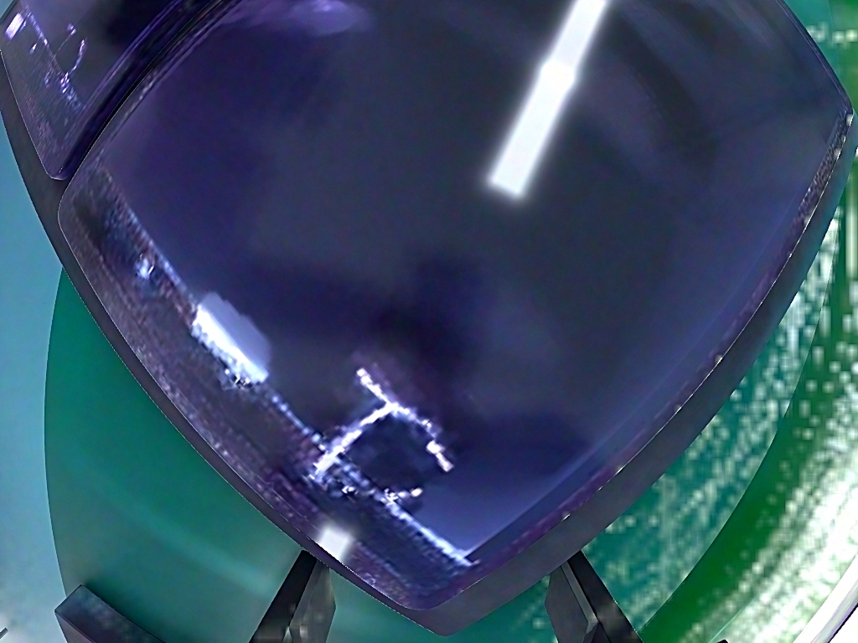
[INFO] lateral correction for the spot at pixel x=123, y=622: left
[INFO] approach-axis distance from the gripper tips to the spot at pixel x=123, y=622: 13 millimeters
